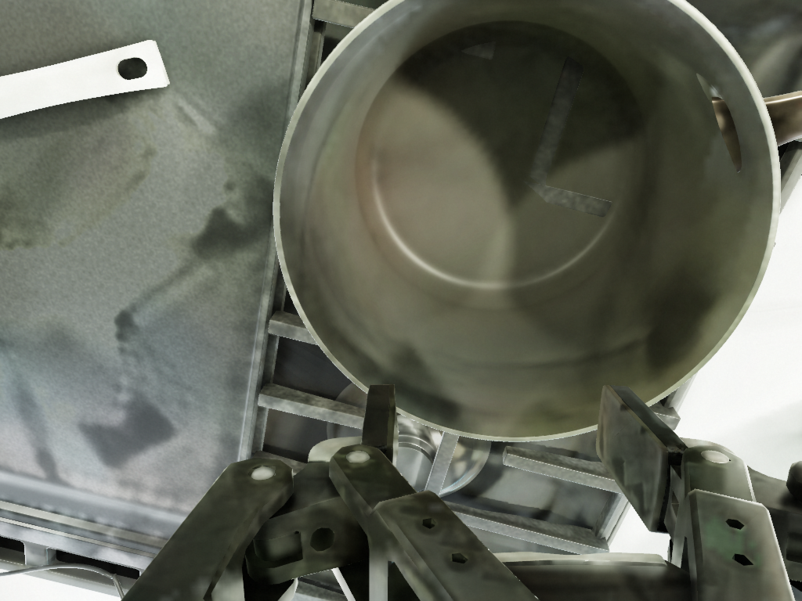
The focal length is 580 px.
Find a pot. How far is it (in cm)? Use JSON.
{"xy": [684, 239], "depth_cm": 24.2}
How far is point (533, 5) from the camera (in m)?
0.220
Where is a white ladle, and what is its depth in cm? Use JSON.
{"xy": [45, 94], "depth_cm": 29.2}
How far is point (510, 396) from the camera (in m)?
0.252
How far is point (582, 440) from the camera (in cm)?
43.0
